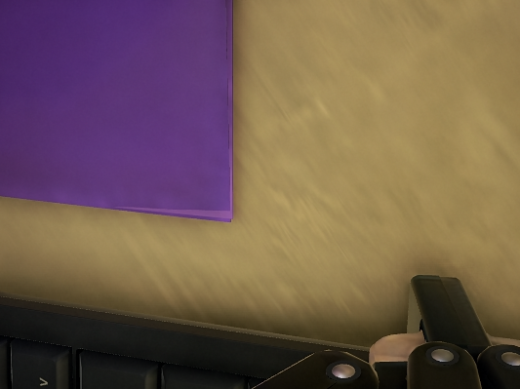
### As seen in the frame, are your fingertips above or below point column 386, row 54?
Below.

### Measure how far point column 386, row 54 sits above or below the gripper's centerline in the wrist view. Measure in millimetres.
61 mm up.

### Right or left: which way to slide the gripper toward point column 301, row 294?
Left.

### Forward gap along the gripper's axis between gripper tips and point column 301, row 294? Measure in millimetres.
13 mm.

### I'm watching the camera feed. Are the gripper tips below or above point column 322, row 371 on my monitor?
Above.

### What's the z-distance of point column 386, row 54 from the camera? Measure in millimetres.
162 mm.

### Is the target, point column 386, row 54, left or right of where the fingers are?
Left.

